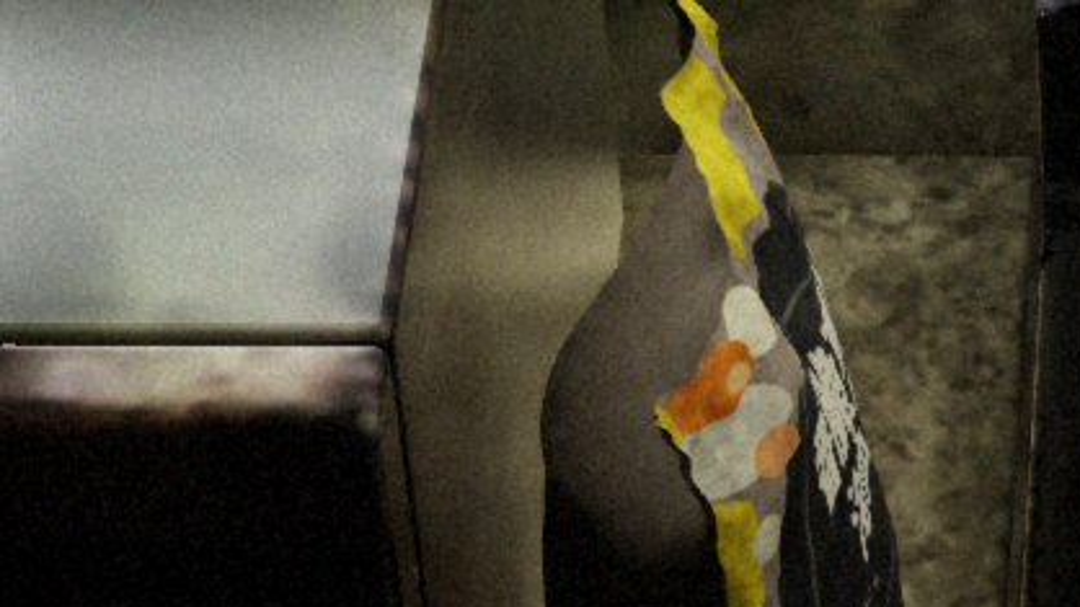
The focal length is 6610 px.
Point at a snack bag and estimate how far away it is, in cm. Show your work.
Location: (665, 401)
Edges: (542, 524), (880, 485)
Span in the image = √((880 - 542)² + (524 - 485)²) = 340 px
Actual span ≈ 10.0 cm
Distance from the camera = focal length · actual span / span in the image = 6610 · 10.0 / 340 = 194.4 cm
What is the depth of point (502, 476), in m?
1.93
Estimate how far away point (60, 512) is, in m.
1.71
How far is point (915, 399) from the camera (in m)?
2.19
